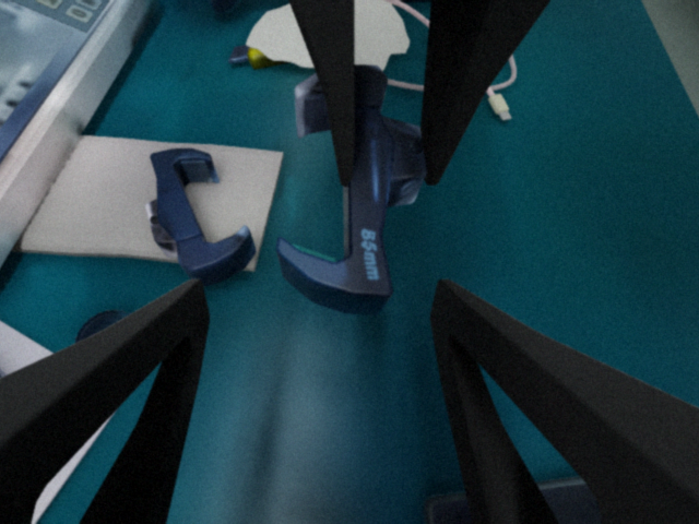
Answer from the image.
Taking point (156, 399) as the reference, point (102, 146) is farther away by 17 cm.
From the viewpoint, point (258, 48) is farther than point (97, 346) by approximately 24 cm.
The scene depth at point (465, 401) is 9 cm.
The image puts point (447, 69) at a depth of 12 cm.
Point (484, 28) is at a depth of 9 cm.
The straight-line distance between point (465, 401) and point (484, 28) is 8 cm.
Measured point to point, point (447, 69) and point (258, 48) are 23 cm apart.
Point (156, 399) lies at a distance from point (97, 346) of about 3 cm.
